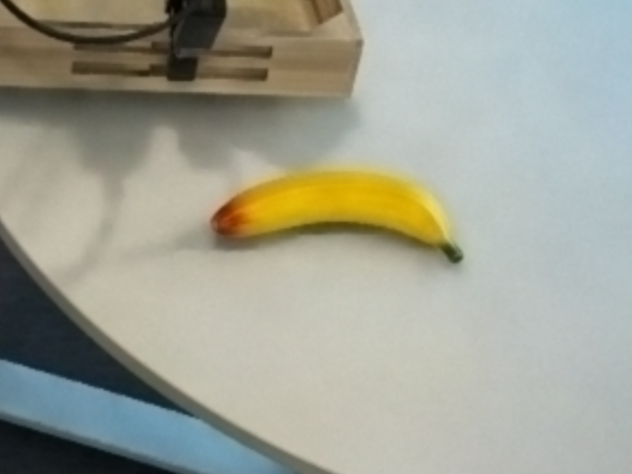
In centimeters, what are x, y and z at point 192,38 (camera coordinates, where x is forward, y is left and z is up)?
(96.2, 8.6, 13.7)

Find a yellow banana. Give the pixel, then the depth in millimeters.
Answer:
(374,192), 1008 millimeters

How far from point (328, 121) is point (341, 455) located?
0.32 m

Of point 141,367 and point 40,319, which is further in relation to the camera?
point 40,319

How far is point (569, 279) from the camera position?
40.82 inches

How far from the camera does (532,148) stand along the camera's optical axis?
1129 millimetres

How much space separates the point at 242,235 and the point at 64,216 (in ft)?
0.42

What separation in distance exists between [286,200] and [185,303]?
0.351 feet

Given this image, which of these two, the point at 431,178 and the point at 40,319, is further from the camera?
the point at 40,319

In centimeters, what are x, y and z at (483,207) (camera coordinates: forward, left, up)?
(107.1, -12.8, 2.2)

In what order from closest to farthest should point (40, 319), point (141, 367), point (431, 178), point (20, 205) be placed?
point (141, 367) → point (20, 205) → point (431, 178) → point (40, 319)

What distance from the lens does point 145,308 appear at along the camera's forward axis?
0.94 meters

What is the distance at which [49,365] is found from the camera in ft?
5.94

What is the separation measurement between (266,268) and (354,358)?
0.09 m

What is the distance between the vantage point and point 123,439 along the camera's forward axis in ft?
5.66

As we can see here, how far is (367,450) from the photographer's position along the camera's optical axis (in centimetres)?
89.5

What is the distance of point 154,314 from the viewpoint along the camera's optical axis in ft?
3.07

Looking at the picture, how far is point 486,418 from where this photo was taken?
3.062 ft
